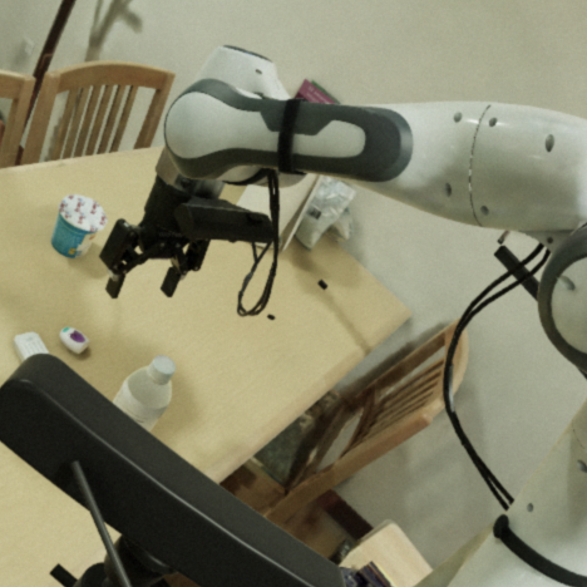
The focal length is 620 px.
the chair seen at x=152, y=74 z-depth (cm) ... 164.4
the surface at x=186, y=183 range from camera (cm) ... 68.8
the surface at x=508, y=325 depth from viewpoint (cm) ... 155.2
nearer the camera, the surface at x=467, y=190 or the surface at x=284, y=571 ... surface at x=284, y=571
